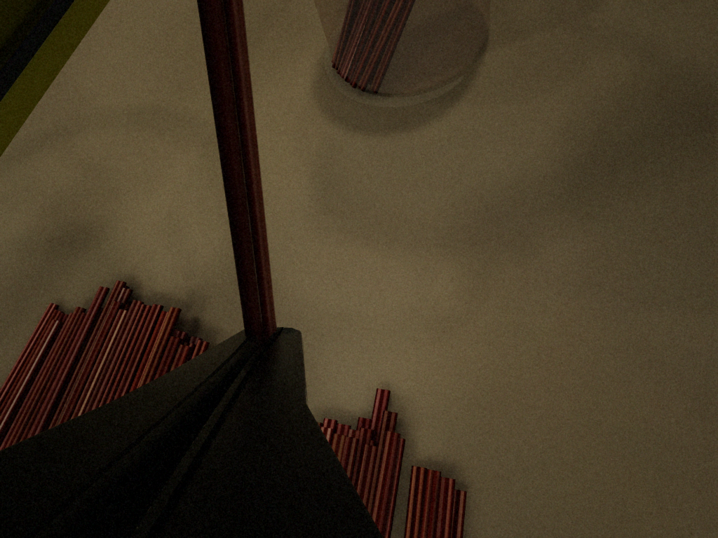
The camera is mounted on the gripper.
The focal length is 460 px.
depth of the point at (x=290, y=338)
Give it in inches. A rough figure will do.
3 in

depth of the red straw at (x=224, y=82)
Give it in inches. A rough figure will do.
2 in

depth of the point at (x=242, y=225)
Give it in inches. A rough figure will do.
3 in

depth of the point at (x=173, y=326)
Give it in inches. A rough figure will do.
8 in

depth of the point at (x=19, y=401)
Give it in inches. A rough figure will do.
9 in

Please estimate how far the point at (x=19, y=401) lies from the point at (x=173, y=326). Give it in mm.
86 mm

